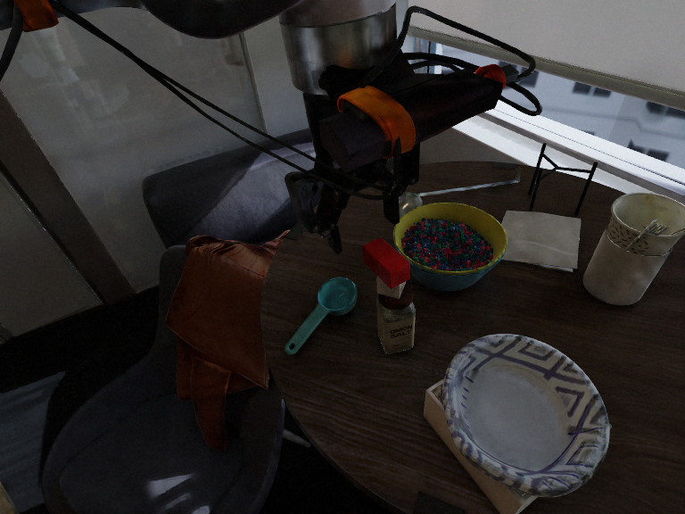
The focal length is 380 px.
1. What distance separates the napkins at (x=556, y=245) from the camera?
Roughly 652mm
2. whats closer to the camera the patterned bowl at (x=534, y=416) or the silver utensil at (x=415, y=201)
The patterned bowl
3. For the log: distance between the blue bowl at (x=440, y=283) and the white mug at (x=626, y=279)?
Roughly 251mm
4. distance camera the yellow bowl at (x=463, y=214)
Roughly 663mm
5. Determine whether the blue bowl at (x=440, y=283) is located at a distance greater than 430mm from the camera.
Yes
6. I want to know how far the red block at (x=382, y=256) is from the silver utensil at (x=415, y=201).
Roughly 313mm
